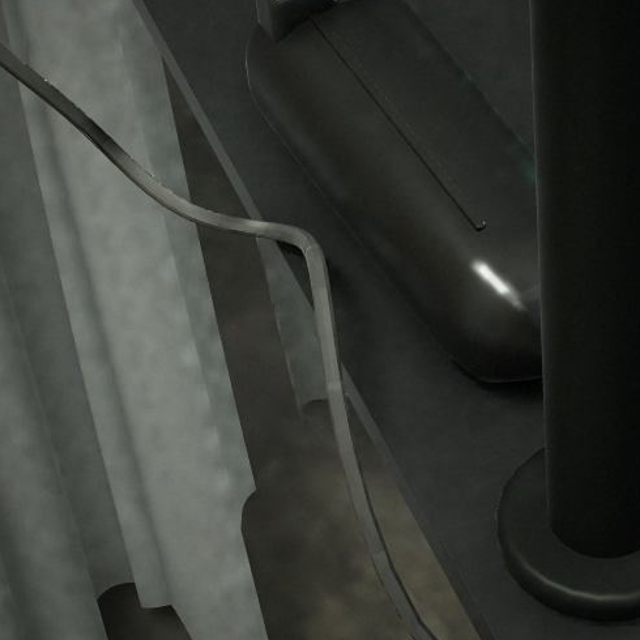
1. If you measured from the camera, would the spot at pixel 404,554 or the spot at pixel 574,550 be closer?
The spot at pixel 574,550, it seems.
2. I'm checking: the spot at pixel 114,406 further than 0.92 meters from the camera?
yes
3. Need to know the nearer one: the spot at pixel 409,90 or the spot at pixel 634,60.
The spot at pixel 634,60 is nearer.
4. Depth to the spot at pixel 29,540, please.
1.337 meters, roughly.
